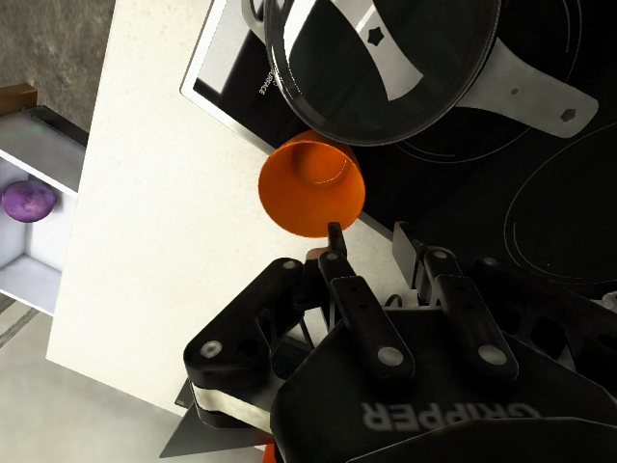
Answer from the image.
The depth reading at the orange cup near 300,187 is 27 cm.
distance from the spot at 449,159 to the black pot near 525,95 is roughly 10 cm
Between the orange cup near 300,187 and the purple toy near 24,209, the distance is 56 cm.
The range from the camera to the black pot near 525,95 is 16 cm.
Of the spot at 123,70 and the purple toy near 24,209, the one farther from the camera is the purple toy near 24,209.
